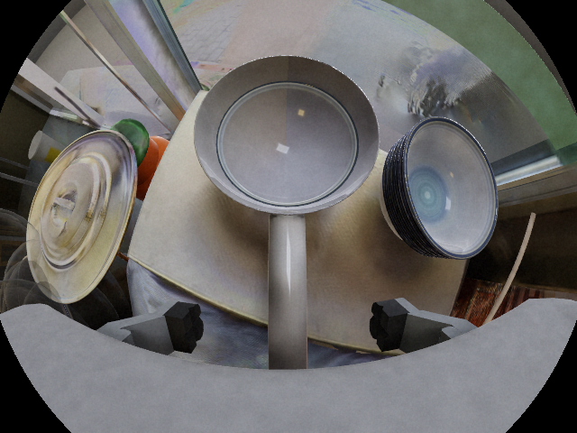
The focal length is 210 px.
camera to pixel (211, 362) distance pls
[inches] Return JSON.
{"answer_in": 12.4}
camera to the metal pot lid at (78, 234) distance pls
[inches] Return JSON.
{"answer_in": 13.0}
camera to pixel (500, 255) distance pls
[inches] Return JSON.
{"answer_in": 11.4}
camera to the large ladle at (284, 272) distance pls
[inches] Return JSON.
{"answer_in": 6.9}
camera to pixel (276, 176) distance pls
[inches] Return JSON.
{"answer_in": 11.0}
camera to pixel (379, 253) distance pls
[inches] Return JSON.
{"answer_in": 12.7}
